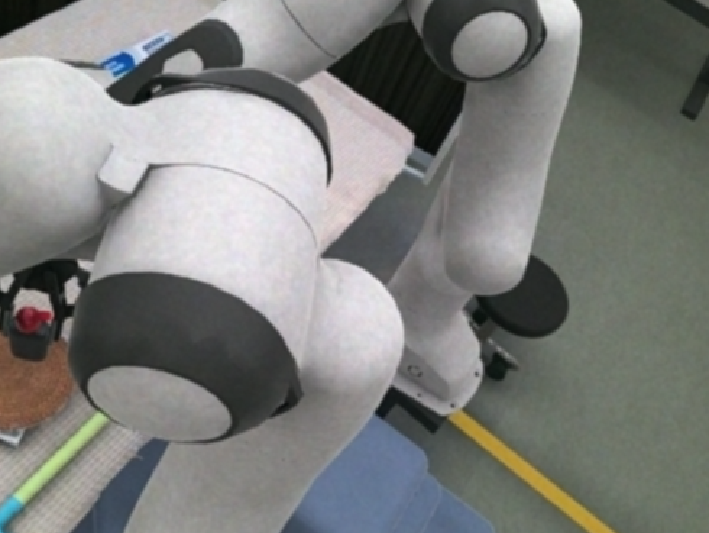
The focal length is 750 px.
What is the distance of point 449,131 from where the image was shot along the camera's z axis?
2379mm

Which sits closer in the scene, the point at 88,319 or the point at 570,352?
the point at 88,319

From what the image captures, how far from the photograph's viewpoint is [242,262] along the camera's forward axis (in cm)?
33.5

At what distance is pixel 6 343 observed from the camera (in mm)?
997

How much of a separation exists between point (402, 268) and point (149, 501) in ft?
1.915

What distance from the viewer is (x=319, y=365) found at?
1.347 feet

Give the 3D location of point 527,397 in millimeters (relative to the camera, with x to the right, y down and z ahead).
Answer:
(494, 375, 2166)

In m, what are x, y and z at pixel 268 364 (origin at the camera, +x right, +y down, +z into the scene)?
(-0.039, 0.044, 0.335)

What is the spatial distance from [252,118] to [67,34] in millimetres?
1199

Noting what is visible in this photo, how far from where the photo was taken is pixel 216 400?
0.323 metres

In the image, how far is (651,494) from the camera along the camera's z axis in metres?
2.110

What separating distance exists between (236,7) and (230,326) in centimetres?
44.1

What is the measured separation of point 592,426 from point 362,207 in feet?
3.868

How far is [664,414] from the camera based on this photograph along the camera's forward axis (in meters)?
2.296

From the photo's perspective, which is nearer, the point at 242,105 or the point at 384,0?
the point at 242,105

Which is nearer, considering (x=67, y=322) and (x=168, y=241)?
(x=168, y=241)

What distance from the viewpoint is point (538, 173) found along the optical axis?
859 mm
